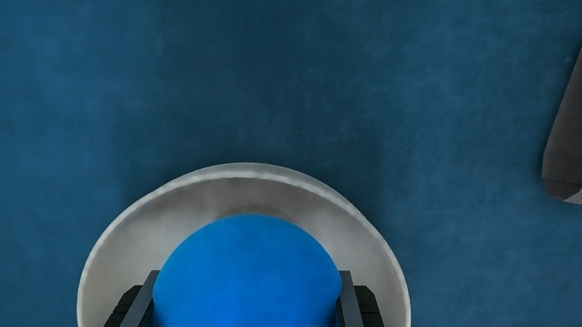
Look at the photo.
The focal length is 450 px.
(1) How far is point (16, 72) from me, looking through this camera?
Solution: ~18.9 cm
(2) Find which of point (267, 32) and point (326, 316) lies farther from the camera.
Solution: point (267, 32)
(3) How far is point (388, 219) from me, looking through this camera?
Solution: ~20.9 cm
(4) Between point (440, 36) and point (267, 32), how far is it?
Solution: ~7.1 cm
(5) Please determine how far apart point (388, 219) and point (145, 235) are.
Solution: ~10.7 cm
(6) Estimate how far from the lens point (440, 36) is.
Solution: ~18.5 cm
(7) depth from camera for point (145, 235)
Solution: ~18.5 cm
